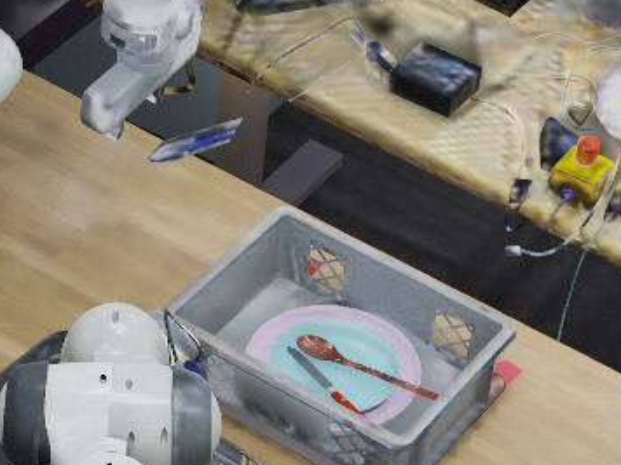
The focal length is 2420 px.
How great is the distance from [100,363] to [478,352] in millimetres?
1049

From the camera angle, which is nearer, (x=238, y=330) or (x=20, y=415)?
(x=20, y=415)

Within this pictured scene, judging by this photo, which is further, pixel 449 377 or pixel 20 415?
pixel 449 377

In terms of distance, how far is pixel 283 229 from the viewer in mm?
3426

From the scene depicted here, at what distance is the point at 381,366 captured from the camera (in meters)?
3.357

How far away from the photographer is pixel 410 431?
10.209 feet

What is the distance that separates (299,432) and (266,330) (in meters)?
0.215

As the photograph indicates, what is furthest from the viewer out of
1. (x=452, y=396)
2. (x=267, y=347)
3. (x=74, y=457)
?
(x=267, y=347)

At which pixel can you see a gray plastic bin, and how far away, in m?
[210, 303], 3.326 m

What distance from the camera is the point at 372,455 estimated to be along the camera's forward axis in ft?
10.353

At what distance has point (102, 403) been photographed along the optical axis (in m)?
2.332

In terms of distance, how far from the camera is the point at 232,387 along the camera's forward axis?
325.0 centimetres

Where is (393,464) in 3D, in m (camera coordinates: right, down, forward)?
(0.108, 0.302, 3.141)

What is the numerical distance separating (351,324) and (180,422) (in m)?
1.073

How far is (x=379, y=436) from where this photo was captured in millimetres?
3101

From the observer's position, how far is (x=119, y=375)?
2.357 metres

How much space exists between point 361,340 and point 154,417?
1.080 meters

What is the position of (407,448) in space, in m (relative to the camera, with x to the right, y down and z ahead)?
(0.124, 0.278, 3.103)
